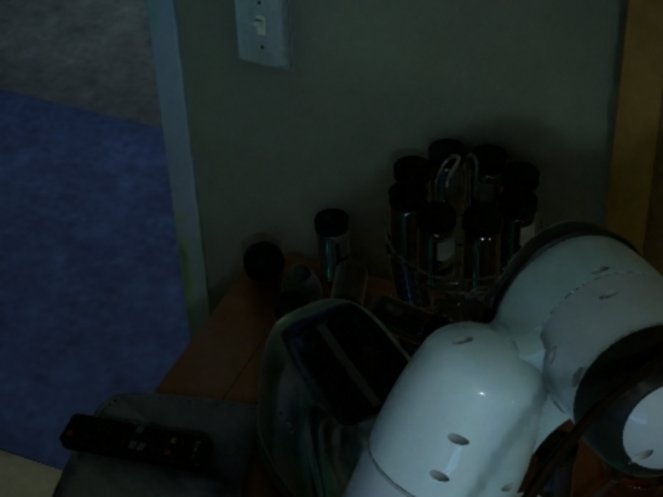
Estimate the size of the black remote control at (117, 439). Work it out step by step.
True size ≈ 17.5 cm
Edge pixels: (62, 429), (212, 457)
Size in the image = √((212 − 62)² + (457 − 429)²) = 153 px
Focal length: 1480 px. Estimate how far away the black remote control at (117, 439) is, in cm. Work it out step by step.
Depth = focal length × true size ÷ size in the image = 1480 × 17.5 ÷ 153 = 169.3 cm
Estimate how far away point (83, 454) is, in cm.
164.2
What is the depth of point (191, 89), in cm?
183.3
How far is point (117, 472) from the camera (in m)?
1.62
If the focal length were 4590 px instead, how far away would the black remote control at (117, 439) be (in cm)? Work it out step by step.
Depth = focal length × true size ÷ size in the image = 4590 × 17.5 ÷ 153 = 525.0 cm
